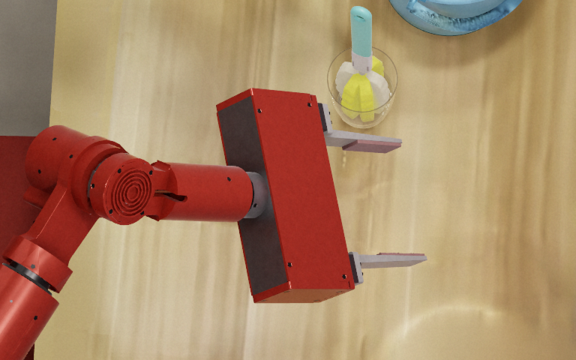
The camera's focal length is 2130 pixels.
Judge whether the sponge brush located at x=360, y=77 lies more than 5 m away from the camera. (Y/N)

N

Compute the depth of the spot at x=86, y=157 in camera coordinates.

1.56 m

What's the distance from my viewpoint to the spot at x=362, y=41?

2.10 m

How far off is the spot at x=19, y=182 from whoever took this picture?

2.80 m

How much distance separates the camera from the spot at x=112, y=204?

1.54 m

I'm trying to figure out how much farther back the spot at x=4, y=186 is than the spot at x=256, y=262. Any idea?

1.15 m

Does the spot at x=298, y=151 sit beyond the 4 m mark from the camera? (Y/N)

N

